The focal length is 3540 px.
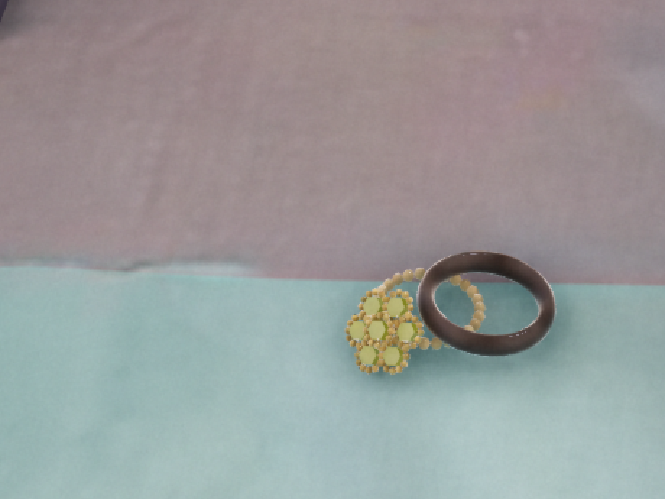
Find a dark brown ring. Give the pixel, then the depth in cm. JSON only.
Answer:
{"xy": [495, 262], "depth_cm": 58.1}

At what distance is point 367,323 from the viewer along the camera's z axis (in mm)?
572

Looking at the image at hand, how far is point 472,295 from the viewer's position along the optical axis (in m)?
0.581

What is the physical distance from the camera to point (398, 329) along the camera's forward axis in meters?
0.570

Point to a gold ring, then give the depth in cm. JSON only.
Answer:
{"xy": [370, 350], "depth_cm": 57.2}

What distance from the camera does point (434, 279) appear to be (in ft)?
1.889

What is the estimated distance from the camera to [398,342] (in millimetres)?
570

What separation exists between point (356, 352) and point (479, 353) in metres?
0.021

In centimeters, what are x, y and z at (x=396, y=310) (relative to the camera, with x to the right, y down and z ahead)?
(1.0, 1.0, 57.1)

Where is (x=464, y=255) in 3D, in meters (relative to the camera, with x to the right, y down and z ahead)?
(0.022, 0.001, 0.580)

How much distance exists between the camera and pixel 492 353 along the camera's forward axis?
56.7cm

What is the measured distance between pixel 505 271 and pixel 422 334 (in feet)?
0.070

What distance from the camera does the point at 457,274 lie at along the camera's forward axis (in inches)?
22.88

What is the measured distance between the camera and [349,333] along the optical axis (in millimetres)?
576
